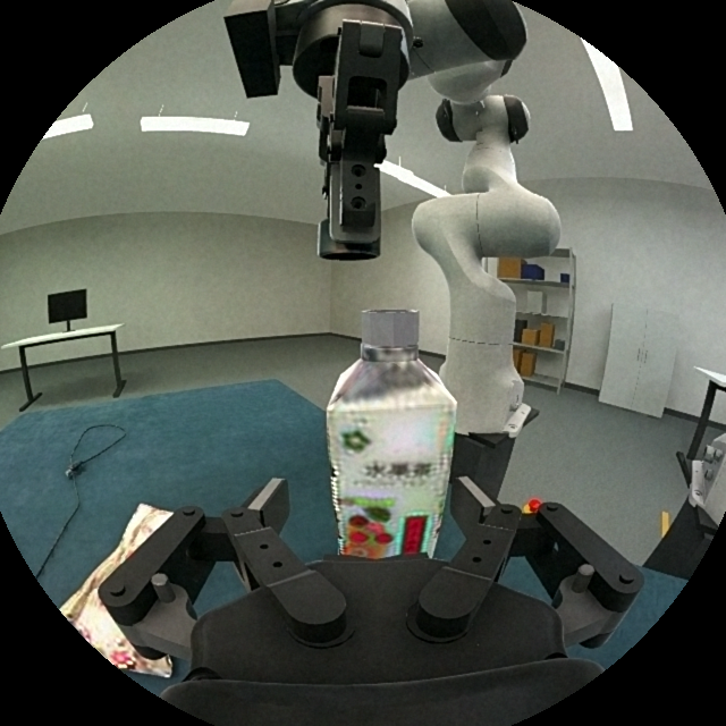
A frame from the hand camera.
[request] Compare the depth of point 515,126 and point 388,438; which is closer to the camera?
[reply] Point 388,438.
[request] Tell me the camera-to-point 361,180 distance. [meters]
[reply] Around 0.095 meters.
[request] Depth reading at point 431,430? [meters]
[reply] Around 0.111 meters.
